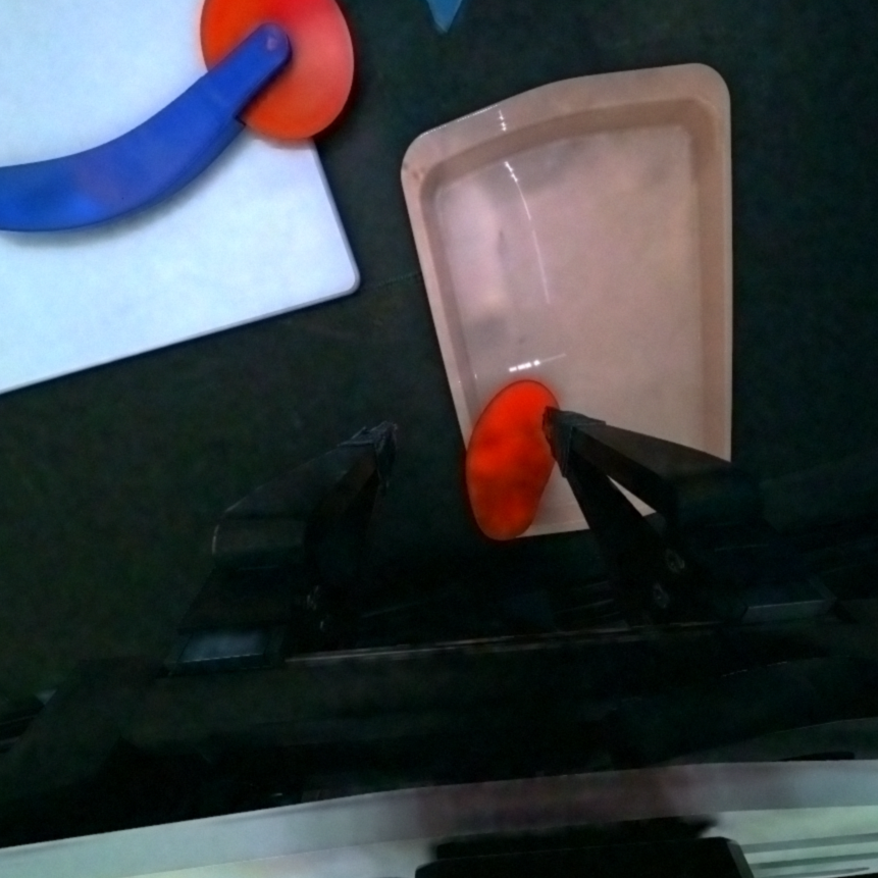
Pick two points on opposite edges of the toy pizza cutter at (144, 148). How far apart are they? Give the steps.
Actual size ≈ 16.2 cm
Opposite edges: (34, 234), (335, 2)
Size in the image = √((335 - 34)² + (234 - 2)²) = 380 px
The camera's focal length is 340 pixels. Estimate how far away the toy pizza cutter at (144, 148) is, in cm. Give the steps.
Depth = focal length · actual size / size in the image = 340 · 16.2 / 380 = 14.5 cm
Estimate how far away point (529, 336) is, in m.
0.184
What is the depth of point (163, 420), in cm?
19.4
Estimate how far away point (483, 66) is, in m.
0.152
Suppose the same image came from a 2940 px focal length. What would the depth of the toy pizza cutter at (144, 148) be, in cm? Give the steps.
Depth = focal length · actual size / size in the image = 2940 · 16.2 / 380 = 125.3 cm
